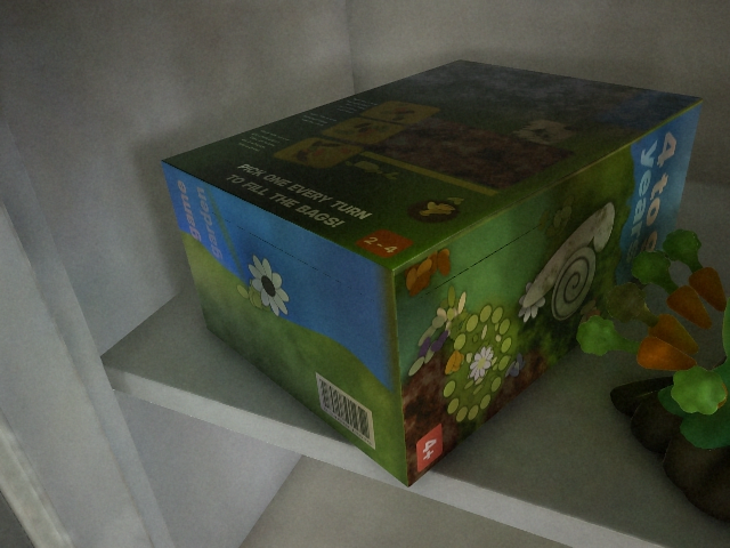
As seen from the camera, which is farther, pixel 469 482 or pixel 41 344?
pixel 41 344

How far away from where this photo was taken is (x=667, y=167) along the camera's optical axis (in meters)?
0.378

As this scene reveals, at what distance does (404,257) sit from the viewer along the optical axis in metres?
0.242

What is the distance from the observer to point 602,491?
291mm

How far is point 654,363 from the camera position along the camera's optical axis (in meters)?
0.307

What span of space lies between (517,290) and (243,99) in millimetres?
300

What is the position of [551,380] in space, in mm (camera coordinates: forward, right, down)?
(357, 108, 62)

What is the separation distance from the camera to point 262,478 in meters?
0.624

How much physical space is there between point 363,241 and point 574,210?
12.4 cm

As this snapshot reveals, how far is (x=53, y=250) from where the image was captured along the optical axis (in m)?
0.352

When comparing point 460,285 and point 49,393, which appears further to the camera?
point 49,393

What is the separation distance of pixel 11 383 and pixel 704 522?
33.4 centimetres

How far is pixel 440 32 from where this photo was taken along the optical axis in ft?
1.946

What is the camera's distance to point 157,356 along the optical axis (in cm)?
40.3

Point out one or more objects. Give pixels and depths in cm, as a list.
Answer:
- board game box (278, 321): 33.2 cm
- toy carrot (625, 308): 32.1 cm

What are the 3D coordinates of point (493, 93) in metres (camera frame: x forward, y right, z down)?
(0.418, 0.087, -0.123)

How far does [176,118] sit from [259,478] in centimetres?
36.5

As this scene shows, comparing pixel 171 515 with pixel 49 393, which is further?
pixel 171 515
